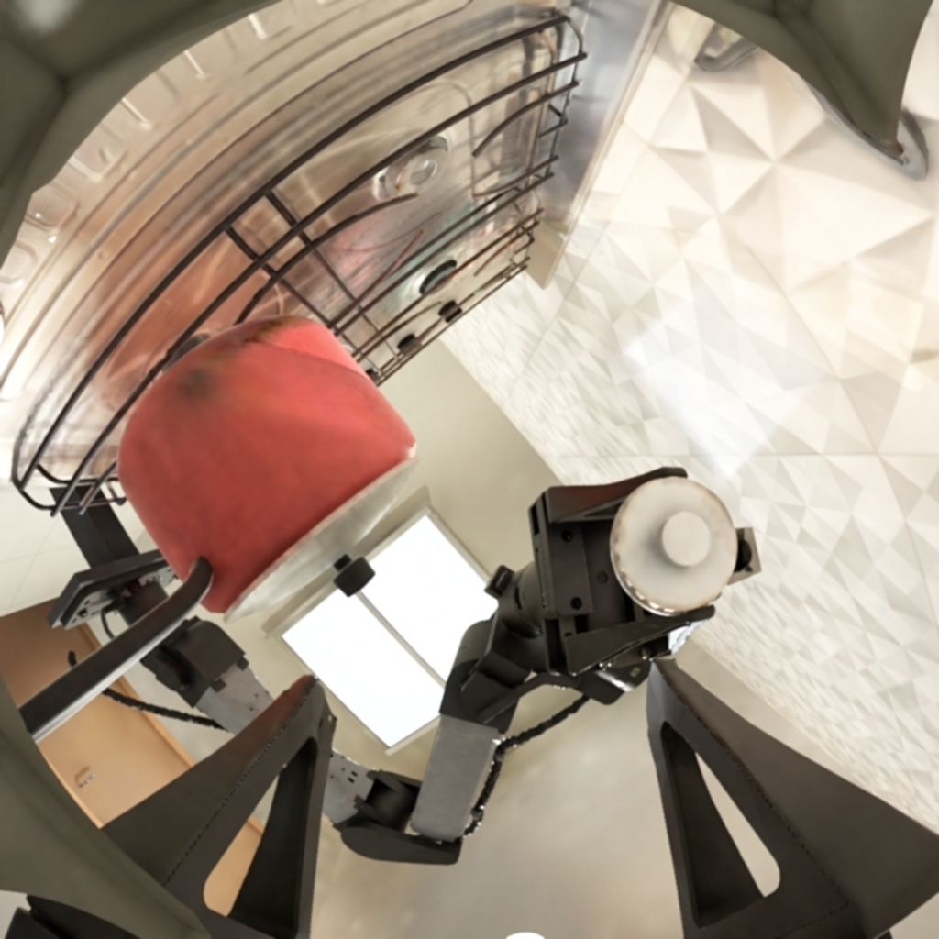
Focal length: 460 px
### In which direction and by how much should the end effector translate sideways to align with the pot lid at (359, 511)? (Unit: cm)
7 centimetres left

### Which is more near to the fingers, the surface at (145, 413) or the surface at (396, 451)?
the surface at (396, 451)

### Need to align with the dark metal grate at (144, 306): what's my horizontal and vertical correction? (Unit: cm)
18 centimetres left / 8 centimetres up

### From the wrist camera view, is the surface at (515, 60) on the gripper's left side? Answer yes or no.
no

### If I'm looking through this camera, how far away is the pot lid? (Unit: cm)
about 25 centimetres

### How far away along the pointing direction is the dark metal grate at (144, 306) from the gripper fingertips? (Unit: cm)
about 15 centimetres

